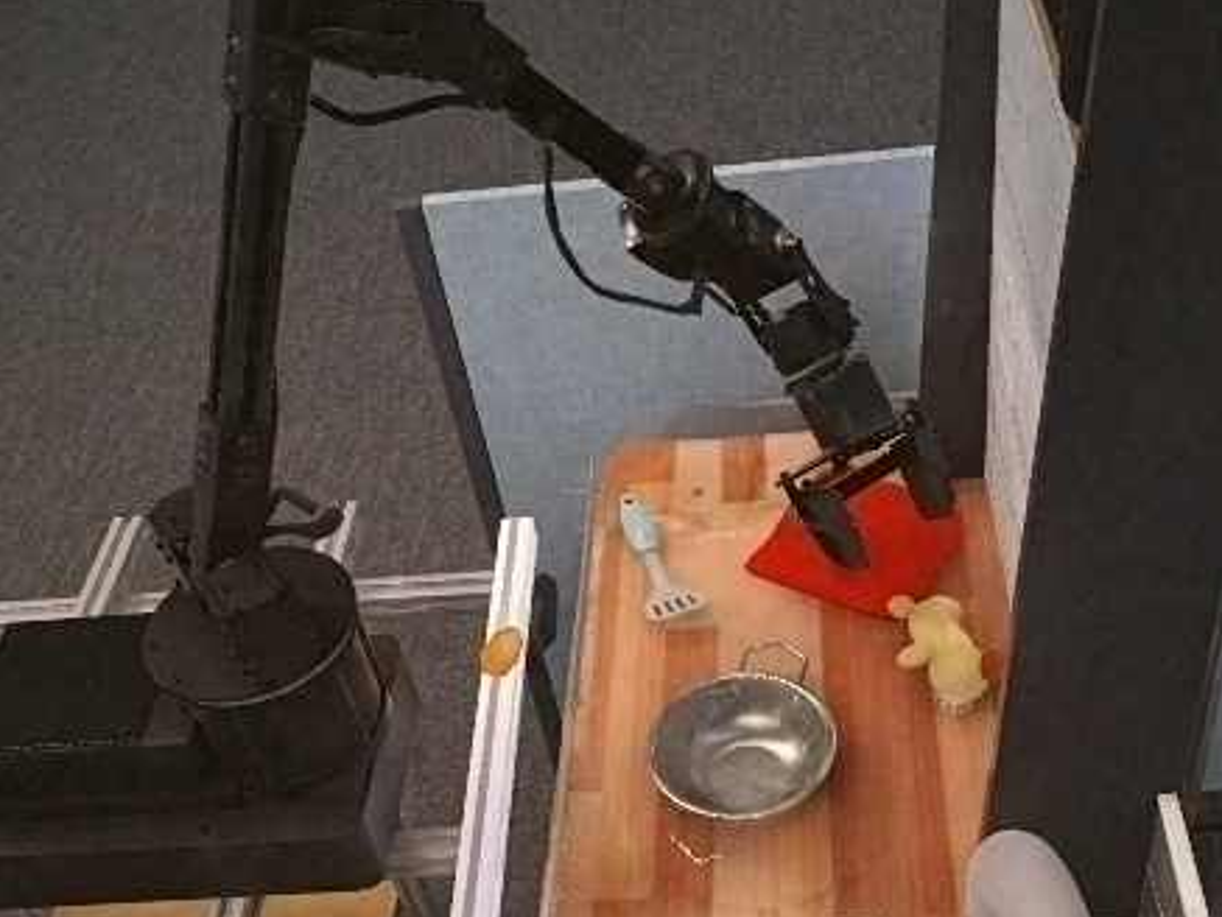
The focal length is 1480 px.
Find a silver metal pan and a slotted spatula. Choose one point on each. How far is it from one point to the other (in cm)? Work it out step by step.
Silver metal pan: pixel (734, 756), depth ≈ 78.1 cm
Slotted spatula: pixel (664, 588), depth ≈ 87.0 cm
Offset in the image plane ≈ 9.9 cm
Depth offset = 87.0 − 78.1 = 8.9 cm
Total distance = √(offset in the image plane² + depth offset²) = √(9.9² + 8.9²) = 13.3 cm
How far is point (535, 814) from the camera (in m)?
1.419
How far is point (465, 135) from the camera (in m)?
2.381
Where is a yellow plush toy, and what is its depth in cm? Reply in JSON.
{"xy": [952, 675], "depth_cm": 77.7}
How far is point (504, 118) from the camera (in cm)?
241.0
